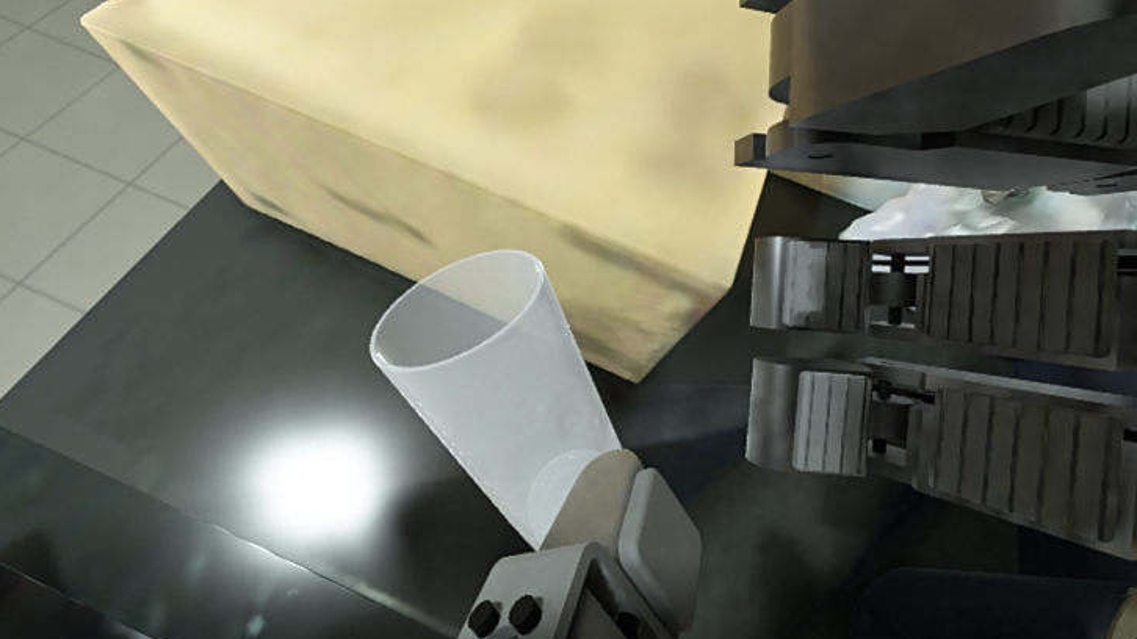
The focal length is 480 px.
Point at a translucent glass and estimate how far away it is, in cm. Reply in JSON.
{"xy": [522, 354], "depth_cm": 16.3}
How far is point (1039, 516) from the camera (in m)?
0.086
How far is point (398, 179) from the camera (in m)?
0.215
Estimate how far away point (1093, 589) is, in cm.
17.4
